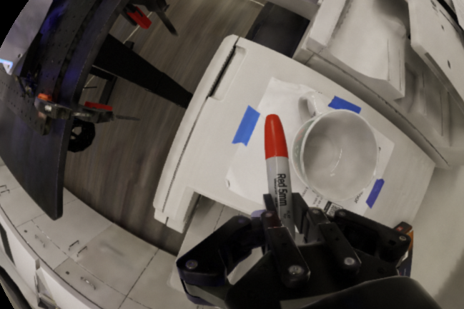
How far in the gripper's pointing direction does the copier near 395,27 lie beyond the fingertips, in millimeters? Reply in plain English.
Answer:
Along the gripper's pointing direction, the copier near 395,27 lies ahead of the fingertips by 138 mm.
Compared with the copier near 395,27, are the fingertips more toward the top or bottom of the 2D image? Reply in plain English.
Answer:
The fingertips are closer to the bottom edge than the copier near 395,27.
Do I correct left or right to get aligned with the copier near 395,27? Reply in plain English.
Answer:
Aligning the TCP with the copier near 395,27 requires a shift to the right.
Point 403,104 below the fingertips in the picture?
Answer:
No.
